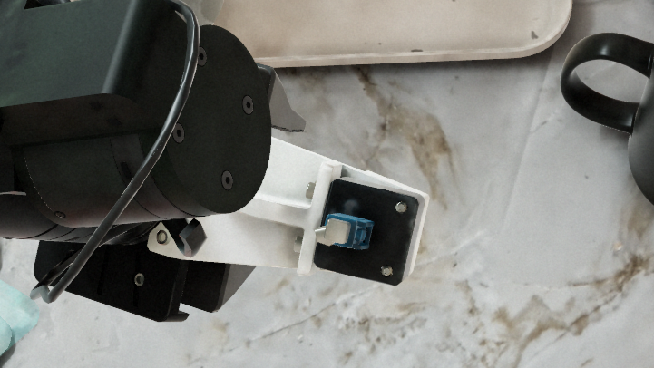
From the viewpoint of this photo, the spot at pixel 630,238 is forty-one inches away.
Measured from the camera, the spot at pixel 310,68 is forty-two inches away.
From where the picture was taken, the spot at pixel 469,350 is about thirty-nine inches away.
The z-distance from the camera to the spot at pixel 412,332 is forty inches.
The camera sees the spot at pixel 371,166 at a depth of forty-one inches.
